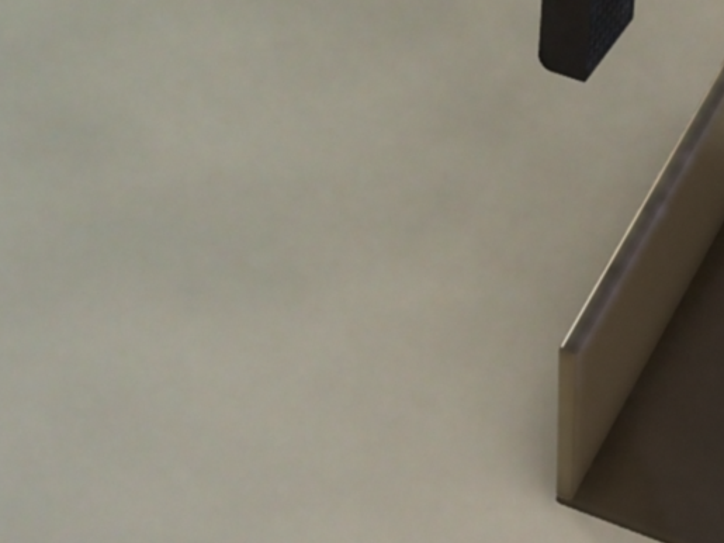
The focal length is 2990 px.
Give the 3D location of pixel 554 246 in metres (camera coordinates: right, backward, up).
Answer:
(0.032, -0.493, 0.004)

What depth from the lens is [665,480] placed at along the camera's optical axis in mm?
460

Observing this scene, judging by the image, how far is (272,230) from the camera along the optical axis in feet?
1.63

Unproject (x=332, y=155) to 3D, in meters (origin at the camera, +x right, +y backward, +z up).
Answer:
(-0.005, -0.507, 0.020)

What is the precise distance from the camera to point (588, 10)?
42.6cm

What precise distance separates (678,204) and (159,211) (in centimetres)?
9.3

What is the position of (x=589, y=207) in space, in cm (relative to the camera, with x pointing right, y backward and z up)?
(3.8, -49.8, 1.1)

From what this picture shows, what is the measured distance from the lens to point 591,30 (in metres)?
0.43

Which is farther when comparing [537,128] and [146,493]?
[537,128]

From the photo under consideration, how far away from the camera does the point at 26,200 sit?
50.4 centimetres

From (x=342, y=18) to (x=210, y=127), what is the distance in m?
0.03

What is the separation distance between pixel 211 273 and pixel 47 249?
0.03 meters

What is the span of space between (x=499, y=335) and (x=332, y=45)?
0.07 metres

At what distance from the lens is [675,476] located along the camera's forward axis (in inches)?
18.14

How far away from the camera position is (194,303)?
1.601 feet

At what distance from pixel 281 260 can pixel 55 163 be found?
1.77 inches

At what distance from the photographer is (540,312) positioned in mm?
484

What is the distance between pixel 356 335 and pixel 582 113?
61 mm

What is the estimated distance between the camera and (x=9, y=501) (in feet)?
1.52
